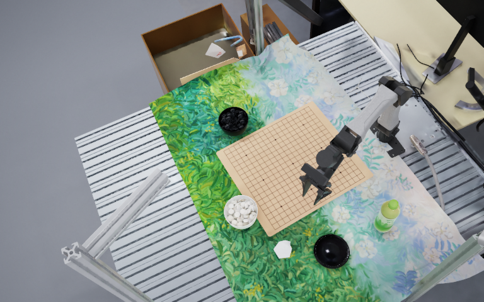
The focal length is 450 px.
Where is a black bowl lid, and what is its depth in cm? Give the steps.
Position in the image: (336, 255)
Edge pixels: (313, 251), (349, 251)
Size in pixels = 349 − 313 = 36 px
True size ≈ 13.0 cm
Depth = focal length × true size / size in pixels = 450 × 13.0 / 36 = 162.5 cm
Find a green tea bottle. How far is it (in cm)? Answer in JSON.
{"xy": [384, 226], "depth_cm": 163.7}
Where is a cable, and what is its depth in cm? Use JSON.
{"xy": [481, 166], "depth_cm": 179.1}
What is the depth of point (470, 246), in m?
1.10
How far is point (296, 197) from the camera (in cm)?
179.2
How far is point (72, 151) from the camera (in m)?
2.87
